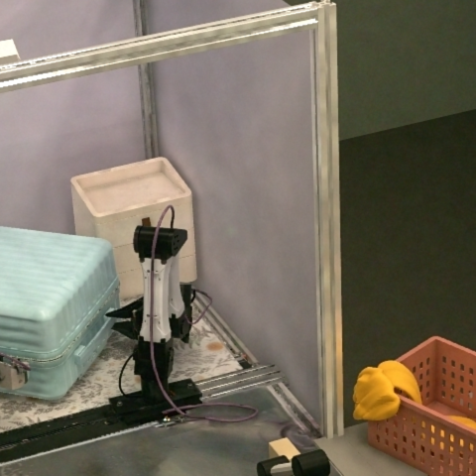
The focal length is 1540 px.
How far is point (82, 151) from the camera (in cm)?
412.8
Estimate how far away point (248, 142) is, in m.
3.507
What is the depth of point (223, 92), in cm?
359.0
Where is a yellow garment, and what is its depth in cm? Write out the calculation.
Position in the image: (381, 399)
Edges: (354, 400), (416, 379)
Apparent size = sqrt((416 - 354)**2 + (400 - 379)**2) = 65 px
Actual size ~ 14.1 cm
Distance from the camera = focal length * actual size / apparent size = 1540 * 14.1 / 65 = 334.1 cm
